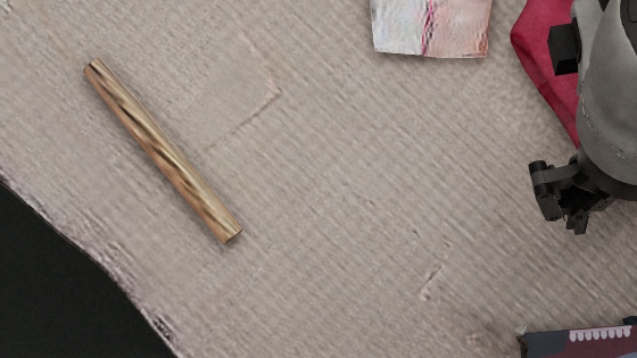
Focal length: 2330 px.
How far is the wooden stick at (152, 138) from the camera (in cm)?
175.5
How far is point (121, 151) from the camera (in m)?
1.760
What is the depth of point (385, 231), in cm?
174.9
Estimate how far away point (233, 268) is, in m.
1.743
